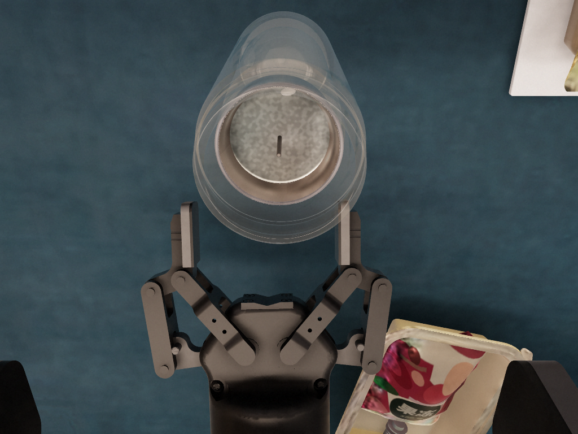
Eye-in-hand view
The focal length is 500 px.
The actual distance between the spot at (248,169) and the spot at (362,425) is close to 38 cm.
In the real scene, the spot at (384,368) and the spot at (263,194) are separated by 30 cm, point to point.
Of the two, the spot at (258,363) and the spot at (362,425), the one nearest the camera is the spot at (258,363).
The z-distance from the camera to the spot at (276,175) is 22 cm.
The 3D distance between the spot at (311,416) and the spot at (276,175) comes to 15 cm.
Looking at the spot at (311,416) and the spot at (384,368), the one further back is the spot at (384,368).
